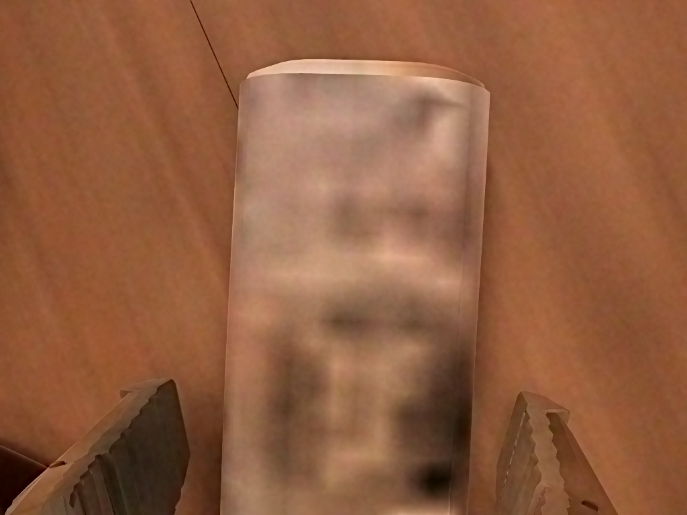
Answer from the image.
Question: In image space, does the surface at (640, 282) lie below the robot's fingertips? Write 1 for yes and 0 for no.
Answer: 0

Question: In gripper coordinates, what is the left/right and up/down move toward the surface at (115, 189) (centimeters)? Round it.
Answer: left by 7; up by 4

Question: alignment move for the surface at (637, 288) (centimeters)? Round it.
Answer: right by 9; up by 2

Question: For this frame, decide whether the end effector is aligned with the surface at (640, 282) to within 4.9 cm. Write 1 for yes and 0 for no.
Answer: 0

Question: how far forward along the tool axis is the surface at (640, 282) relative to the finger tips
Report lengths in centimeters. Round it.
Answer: 3

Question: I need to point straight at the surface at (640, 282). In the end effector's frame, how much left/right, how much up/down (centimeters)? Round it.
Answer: right by 9; up by 2

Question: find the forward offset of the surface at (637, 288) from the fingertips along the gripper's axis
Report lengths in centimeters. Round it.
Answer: 3

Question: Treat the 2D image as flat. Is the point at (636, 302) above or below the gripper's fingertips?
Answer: above

